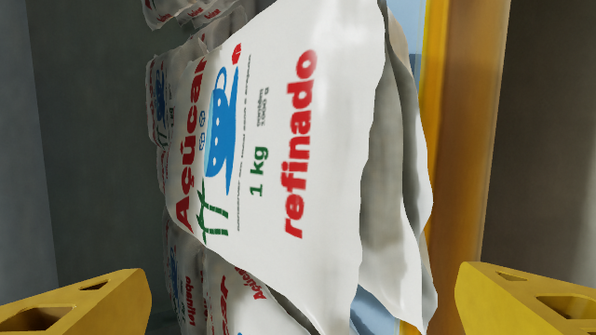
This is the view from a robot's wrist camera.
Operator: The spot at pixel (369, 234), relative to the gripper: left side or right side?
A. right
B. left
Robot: A
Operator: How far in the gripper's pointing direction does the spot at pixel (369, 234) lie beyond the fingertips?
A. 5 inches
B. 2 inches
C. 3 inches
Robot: B
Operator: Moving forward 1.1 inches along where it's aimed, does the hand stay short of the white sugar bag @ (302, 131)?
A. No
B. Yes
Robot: B
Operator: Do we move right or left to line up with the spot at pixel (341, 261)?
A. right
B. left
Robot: A
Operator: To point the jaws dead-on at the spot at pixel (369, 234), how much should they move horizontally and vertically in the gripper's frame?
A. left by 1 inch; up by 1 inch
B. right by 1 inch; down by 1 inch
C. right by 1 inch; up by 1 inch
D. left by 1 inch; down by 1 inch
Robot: B
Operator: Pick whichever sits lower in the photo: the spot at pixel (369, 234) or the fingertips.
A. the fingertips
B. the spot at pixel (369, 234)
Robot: A
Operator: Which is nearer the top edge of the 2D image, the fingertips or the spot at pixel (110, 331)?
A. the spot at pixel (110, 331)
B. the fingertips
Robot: B
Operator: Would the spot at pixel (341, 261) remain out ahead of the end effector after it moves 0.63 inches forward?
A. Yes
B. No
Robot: A
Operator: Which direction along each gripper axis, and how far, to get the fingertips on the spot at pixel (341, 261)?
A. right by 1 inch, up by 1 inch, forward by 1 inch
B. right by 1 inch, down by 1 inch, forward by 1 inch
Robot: B
